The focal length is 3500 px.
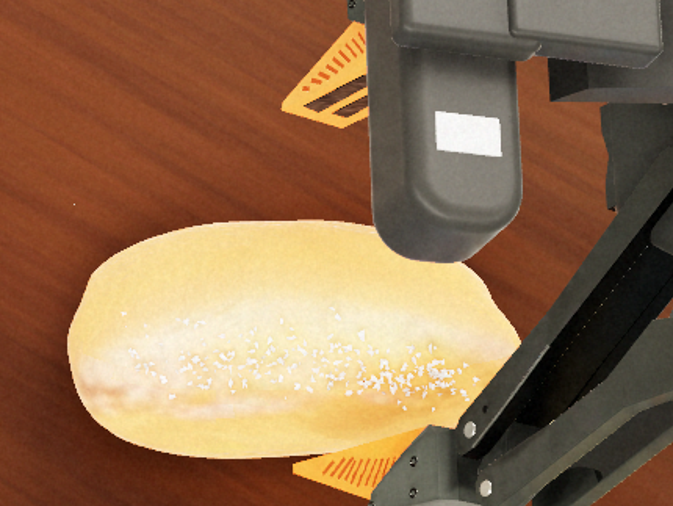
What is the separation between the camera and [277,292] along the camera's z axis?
1072 millimetres

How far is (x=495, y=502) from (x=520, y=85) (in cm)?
22.9

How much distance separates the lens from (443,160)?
857mm

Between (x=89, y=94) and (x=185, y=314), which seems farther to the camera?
(x=89, y=94)

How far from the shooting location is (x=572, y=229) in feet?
3.801

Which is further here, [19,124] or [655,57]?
[19,124]

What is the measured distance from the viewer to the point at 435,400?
1.081 meters

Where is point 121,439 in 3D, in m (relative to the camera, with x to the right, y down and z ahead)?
(-0.069, 0.060, 1.120)

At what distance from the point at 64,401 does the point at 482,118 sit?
0.297 m

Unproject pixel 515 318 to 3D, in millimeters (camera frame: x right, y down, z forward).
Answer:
(59, 22, 1146)

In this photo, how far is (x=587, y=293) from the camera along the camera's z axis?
0.973m

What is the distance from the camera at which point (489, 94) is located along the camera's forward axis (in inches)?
34.18

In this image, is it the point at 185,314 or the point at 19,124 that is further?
the point at 19,124

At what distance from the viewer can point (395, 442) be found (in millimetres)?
1024

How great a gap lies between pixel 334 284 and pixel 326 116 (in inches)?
2.39

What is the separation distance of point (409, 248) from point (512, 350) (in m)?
0.220

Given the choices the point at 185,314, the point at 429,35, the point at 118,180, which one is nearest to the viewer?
the point at 429,35

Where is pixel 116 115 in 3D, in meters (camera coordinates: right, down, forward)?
(-0.073, -0.046, 1.158)

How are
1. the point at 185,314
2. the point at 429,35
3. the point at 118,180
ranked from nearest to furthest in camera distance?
the point at 429,35, the point at 185,314, the point at 118,180

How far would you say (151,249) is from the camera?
3.624 ft

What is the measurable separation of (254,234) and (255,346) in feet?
0.143

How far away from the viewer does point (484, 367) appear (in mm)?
1079

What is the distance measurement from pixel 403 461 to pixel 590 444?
0.232 feet
